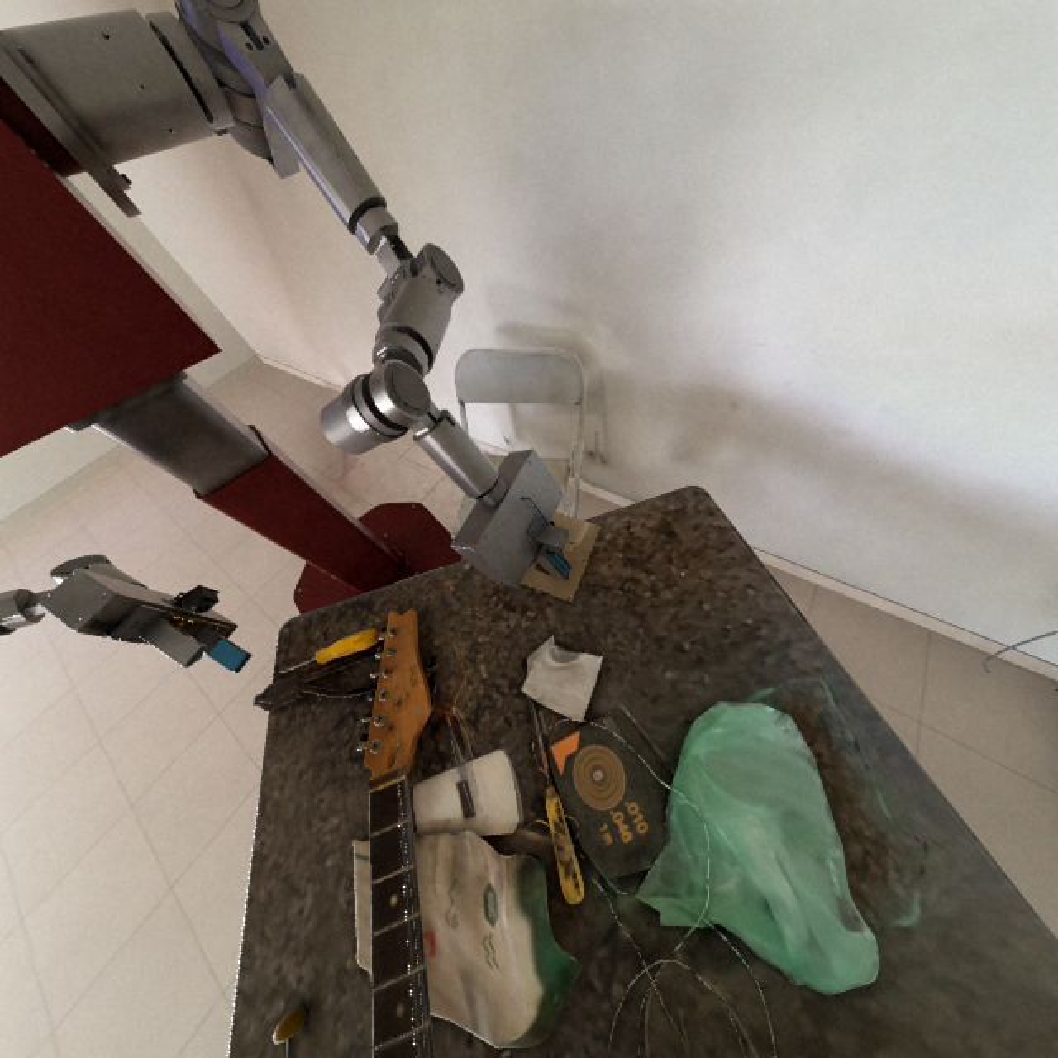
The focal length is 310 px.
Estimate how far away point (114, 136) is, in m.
0.33
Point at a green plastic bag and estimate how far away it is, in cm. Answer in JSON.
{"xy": [799, 933], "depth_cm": 26.4}
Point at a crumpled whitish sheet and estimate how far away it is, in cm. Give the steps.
Pixel: (546, 675)
Edges: (527, 662), (593, 690)
Span in the image = √((593 − 527)² + (690 − 662)²) = 72 px
Physical span ≈ 8.8 cm
Distance = focal length × physical span / span in the image = 310 × 8.8 / 72 = 37.9 cm
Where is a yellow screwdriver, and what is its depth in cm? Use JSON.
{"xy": [569, 876], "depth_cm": 30.8}
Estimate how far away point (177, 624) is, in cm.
38.2
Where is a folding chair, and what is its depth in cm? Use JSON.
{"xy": [493, 377], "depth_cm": 90.2}
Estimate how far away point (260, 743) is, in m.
1.11
